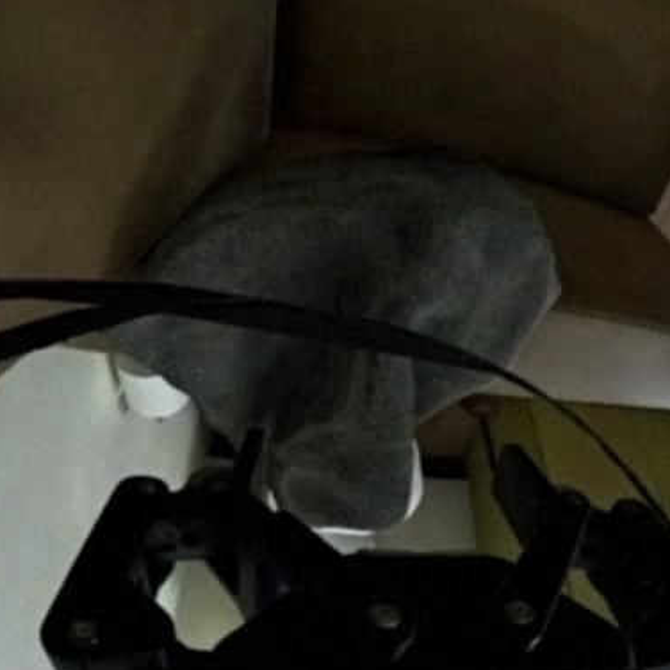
<question>Between pixel 79,583 and pixel 565,68, what's closest to the camera?</question>
<answer>pixel 79,583</answer>
<question>How long would a straight line from pixel 163,546 to pixel 490,41 be?</question>
<answer>483 mm</answer>
<question>Which one is more in the foreground, pixel 168,70 or pixel 660,417?</question>
<answer>pixel 168,70</answer>
<question>Camera-wise, pixel 163,546 or pixel 490,41, which is closer?</question>
<answer>pixel 163,546</answer>
<question>Where along the depth axis is pixel 624,421, counting from the camera?</question>
<answer>1303 mm</answer>
